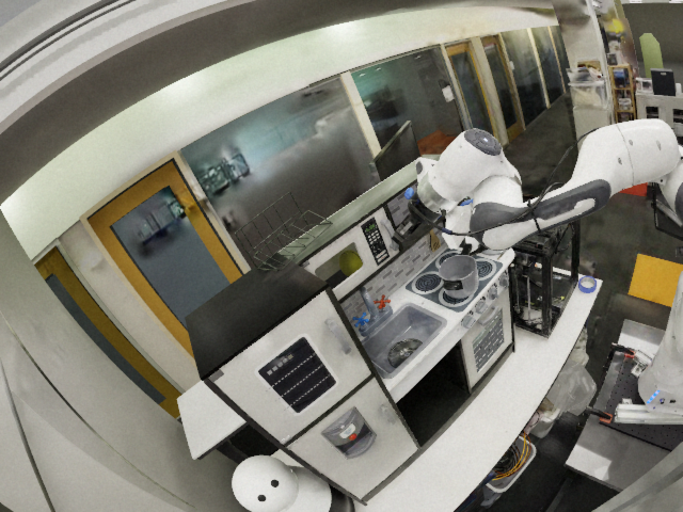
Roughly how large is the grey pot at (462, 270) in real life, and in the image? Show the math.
Actual size: about 11.7 cm
Opposite edges: (439, 277), (477, 267)
Size in pixels = sqrt((477 - 439)^2 + (277 - 267)^2) = 39 px
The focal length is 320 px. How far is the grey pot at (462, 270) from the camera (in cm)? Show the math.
Distance from the camera = focal length * actual size / size in pixels = 320 * 11.7 / 39 = 96.0 cm
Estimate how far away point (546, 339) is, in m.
1.180
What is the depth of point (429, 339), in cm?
84.9
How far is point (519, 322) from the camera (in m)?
1.295
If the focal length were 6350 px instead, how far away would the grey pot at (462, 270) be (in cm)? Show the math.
Distance from the camera = focal length * actual size / size in pixels = 6350 * 11.7 / 39 = 1905.0 cm
